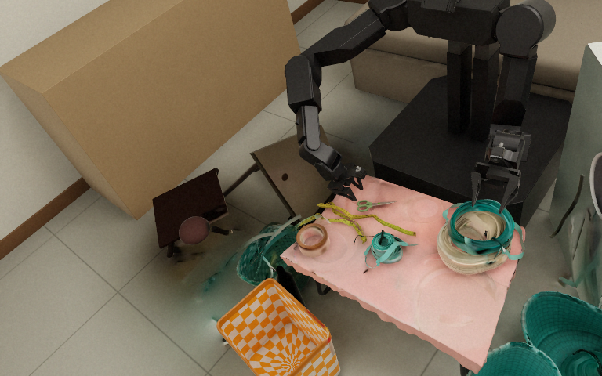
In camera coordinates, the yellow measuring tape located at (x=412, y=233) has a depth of 4.8 ft.
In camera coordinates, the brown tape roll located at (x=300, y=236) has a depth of 5.0 ft.
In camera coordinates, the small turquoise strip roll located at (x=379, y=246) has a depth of 4.6 ft.
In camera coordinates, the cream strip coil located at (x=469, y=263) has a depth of 4.2 ft.
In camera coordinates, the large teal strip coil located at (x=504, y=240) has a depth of 4.2 ft.
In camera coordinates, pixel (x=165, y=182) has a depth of 7.6 ft.
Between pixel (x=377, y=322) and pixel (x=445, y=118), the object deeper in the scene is pixel (x=445, y=118).
